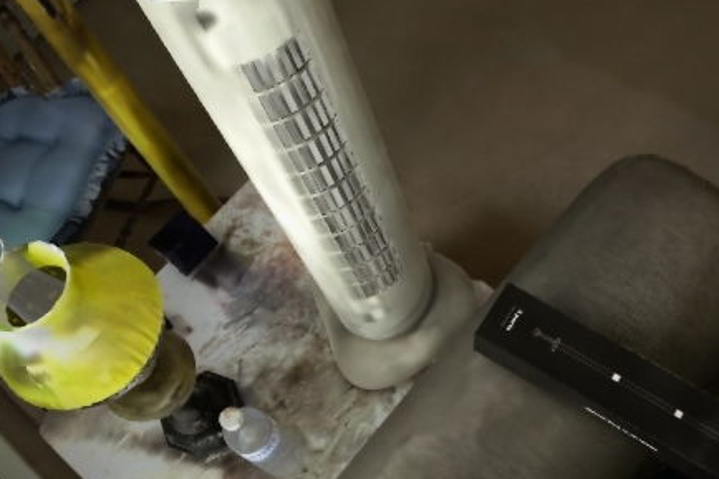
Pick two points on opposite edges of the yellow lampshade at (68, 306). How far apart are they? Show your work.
Actual size ≈ 19.0 cm
Opposite edges: (65, 409), (71, 245)
Apparent size = √((71 - 65)² + (409 - 245)²) = 164 px
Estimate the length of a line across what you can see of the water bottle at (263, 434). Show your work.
Actual size ≈ 6.3 cm
Opposite edges: (247, 458), (273, 420)
Apparent size = √((273 - 247)² + (458 - 420)²) = 46 px
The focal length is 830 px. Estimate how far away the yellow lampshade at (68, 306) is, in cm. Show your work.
Distance = focal length · actual size / apparent size = 830 · 19.0 / 164 = 96.2 cm
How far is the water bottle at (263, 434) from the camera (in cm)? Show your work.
Distance = focal length · actual size / apparent size = 830 · 6.3 / 46 = 113.7 cm
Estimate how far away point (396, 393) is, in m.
1.27
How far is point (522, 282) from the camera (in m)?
1.18
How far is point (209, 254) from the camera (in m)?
1.43
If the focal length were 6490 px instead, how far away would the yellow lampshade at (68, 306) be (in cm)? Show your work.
Distance = focal length · actual size / apparent size = 6490 · 19.0 / 164 = 751.9 cm
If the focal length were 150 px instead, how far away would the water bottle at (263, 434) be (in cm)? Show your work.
Distance = focal length · actual size / apparent size = 150 · 6.3 / 46 = 20.5 cm
